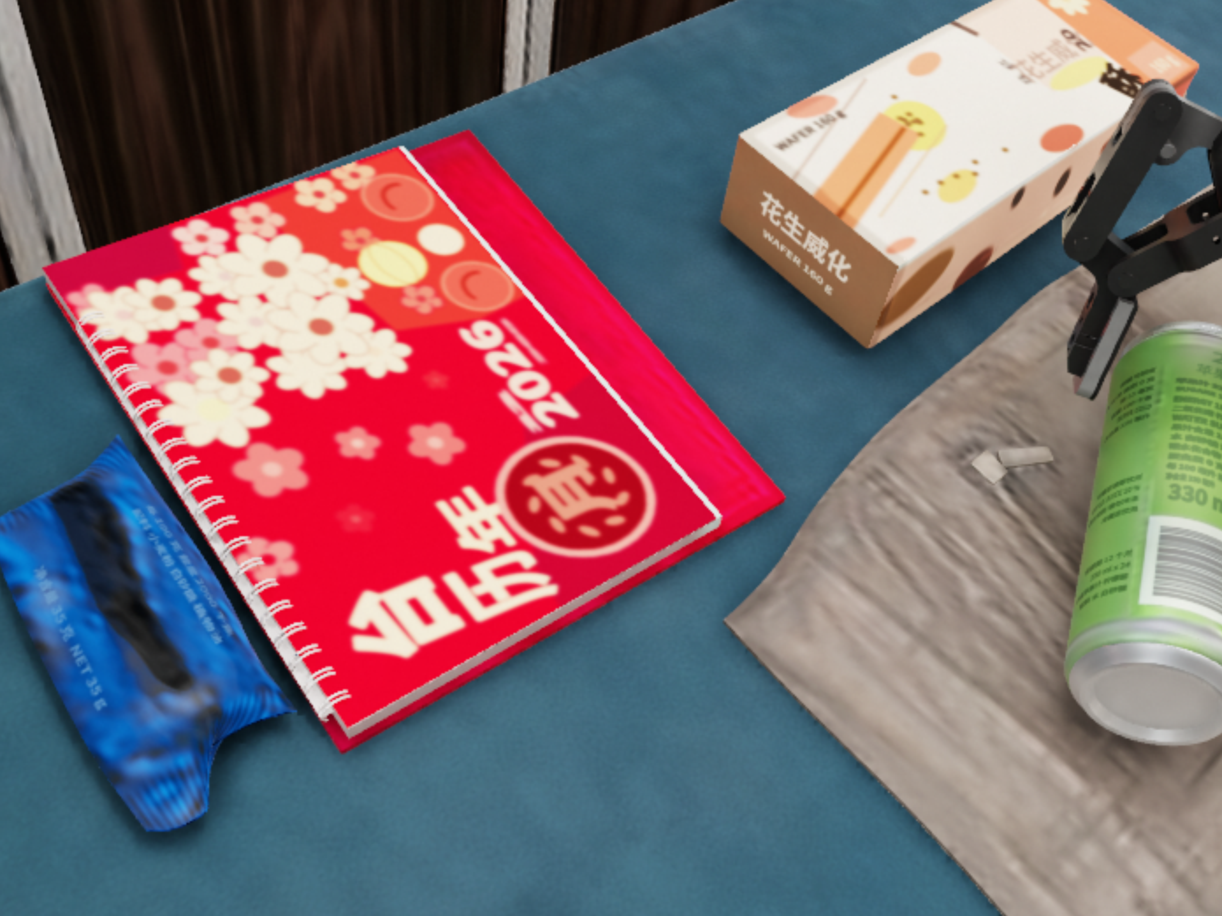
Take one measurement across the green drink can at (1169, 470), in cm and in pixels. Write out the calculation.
Actual span ≈ 15.2 cm
Edges: (1155, 745), (1178, 321)
Span in pixels = √((1178 - 1155)² + (745 - 321)²) = 425 px
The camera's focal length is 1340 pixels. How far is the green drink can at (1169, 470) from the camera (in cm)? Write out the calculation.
Distance from the camera = focal length × actual span / span in pixels = 1340 × 15.2 / 425 = 47.9 cm
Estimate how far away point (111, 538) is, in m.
0.398
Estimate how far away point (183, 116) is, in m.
1.073
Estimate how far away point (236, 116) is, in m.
1.128
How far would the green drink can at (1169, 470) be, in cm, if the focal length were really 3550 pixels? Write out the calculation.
Distance from the camera = focal length × actual span / span in pixels = 3550 × 15.2 / 425 = 127.0 cm
